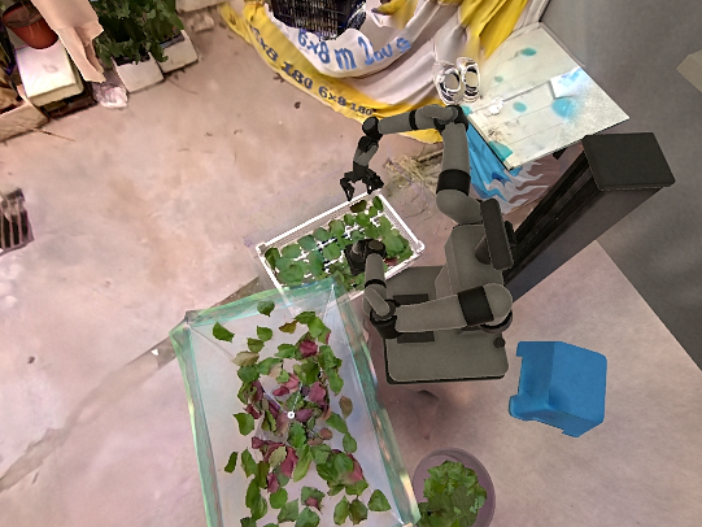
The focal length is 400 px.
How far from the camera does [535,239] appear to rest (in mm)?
960

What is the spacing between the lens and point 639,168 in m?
0.68

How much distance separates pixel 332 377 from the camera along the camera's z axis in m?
1.36

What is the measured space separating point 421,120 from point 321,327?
758 mm

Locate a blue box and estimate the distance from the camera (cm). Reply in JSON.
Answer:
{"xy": [572, 379], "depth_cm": 151.0}

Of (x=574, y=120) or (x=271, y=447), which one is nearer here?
(x=271, y=447)

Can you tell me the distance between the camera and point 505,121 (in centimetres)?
159.0

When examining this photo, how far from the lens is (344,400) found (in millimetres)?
1312

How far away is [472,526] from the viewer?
1463 millimetres

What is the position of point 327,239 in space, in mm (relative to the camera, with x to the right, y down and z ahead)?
(-102, -105, 1734)

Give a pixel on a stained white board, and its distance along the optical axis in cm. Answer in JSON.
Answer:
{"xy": [543, 101], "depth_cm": 161.1}

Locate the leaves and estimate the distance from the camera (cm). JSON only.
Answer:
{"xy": [454, 512], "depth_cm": 143.7}

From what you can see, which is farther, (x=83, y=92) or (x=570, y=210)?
(x=83, y=92)

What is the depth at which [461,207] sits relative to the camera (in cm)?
105.3

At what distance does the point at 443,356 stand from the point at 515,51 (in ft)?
4.39

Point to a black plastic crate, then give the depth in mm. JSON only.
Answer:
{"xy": [352, 20], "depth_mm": 2429}

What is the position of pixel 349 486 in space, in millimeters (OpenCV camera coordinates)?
(-5, 693, 1264)

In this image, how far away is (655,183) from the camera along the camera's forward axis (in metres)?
0.67

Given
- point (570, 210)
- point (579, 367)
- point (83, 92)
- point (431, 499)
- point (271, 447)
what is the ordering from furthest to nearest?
point (83, 92), point (579, 367), point (431, 499), point (271, 447), point (570, 210)

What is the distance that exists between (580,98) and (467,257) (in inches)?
41.71

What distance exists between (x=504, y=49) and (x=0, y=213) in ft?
8.41

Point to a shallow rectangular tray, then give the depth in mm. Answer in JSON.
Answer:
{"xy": [384, 458], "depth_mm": 1194}
